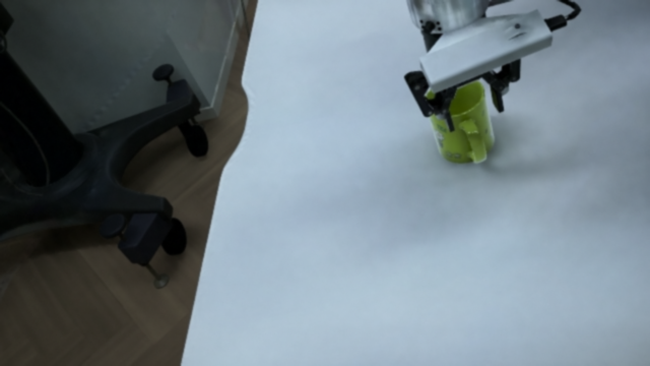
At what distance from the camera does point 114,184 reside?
205.0 centimetres

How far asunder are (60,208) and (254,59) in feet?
3.408

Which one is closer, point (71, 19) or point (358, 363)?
point (358, 363)

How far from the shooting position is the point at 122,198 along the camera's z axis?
6.534 feet

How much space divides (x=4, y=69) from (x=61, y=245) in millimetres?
708

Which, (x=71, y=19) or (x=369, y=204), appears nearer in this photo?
(x=369, y=204)

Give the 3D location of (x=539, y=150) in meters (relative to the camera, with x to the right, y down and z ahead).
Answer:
(0.307, -0.046, 0.926)

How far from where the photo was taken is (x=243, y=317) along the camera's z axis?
899 mm

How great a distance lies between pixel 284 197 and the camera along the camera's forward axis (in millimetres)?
1037

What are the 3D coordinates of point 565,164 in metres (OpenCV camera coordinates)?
(0.331, -0.026, 0.895)

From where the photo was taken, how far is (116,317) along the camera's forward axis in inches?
78.75

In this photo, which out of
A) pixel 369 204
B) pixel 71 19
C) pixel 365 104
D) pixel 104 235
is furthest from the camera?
pixel 71 19

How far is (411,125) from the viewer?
105.4cm

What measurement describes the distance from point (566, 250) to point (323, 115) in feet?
1.649

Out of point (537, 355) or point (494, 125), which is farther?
point (494, 125)

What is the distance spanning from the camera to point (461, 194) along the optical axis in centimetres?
91.9

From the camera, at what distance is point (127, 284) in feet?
6.837

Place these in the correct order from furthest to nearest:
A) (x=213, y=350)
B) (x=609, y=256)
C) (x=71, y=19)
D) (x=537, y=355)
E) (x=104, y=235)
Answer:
(x=71, y=19)
(x=104, y=235)
(x=213, y=350)
(x=609, y=256)
(x=537, y=355)

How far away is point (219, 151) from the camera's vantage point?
7.864 feet

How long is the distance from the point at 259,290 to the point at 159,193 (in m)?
1.513

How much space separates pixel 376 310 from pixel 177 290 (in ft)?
4.206

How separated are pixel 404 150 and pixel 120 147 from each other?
1434mm

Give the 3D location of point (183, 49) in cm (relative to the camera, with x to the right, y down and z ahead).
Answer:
(-52.1, -49.1, 238.6)
